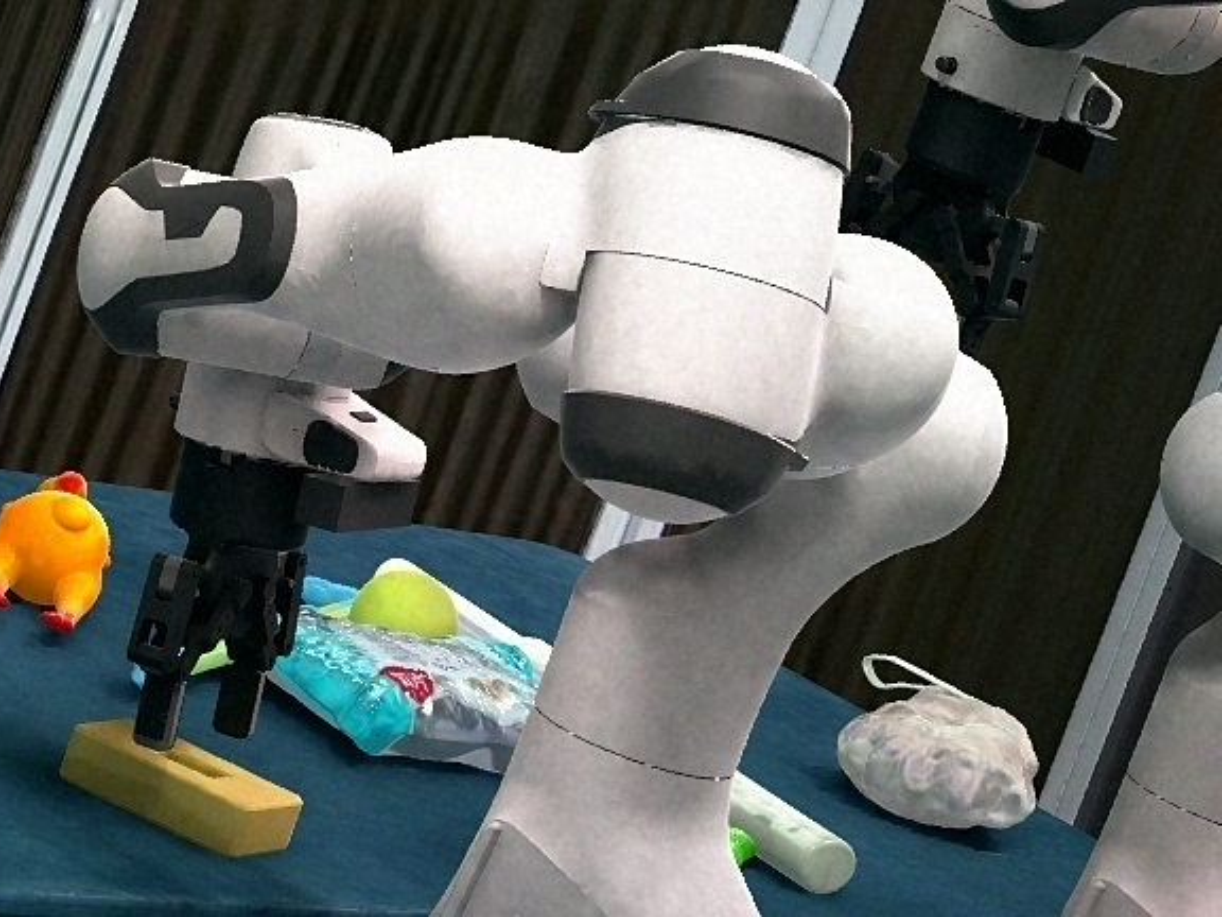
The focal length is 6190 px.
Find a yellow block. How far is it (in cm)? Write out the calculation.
Pixel: (183, 807)
Opposite edges: (72, 735), (290, 840)
Span in pixels = √((290 − 72)² + (840 − 735)²) = 242 px
Physical span ≈ 12.9 cm
Depth = focal length × physical span / span in pixels = 6190 × 12.9 / 242 = 330.0 cm
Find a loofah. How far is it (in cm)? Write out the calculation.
Pixel: (966, 737)
Opposite edges: (858, 717), (1035, 804)
Span in pixels = √((1035 − 858)² + (804 − 717)²) = 197 px
Physical span ≈ 12.5 cm
Depth = focal length × physical span / span in pixels = 6190 × 12.5 / 197 = 392.8 cm
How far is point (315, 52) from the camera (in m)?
4.220
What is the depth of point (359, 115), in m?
4.249
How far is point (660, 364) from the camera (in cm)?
277.8
